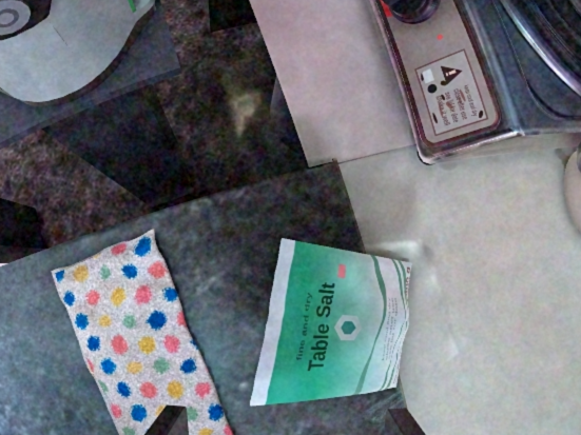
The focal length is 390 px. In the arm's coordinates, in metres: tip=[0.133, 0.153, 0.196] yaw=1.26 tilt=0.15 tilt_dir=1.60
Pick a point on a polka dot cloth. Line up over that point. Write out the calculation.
Polka dot cloth: at (114, 320)
Spot straight below the gripper: (262, 357)
Offset right in the picture ≈ -0.117 m
Offset up in the picture ≈ 0.011 m
Picture right, in the arm's axes = (cos(yaw), sin(yaw)) = (cos(1.26), sin(1.26)) = (0.306, 0.952)
Picture up, in the arm's axes = (-sin(yaw), cos(yaw)) = (-0.952, 0.306)
Move = offset right × picture right + offset up × picture up = -0.117 × (0.306, 0.952) + 0.011 × (-0.952, 0.306) = (-0.046, -0.108) m
Goal = tip + move = (0.133, 0.153) + (-0.046, -0.108) = (0.087, 0.045) m
Distance to move = √((-0.046)² + (-0.108)²) = 0.117 m
Lined up to begin with (within 0.02 m)? 0.117 ≥ 0.02, so no
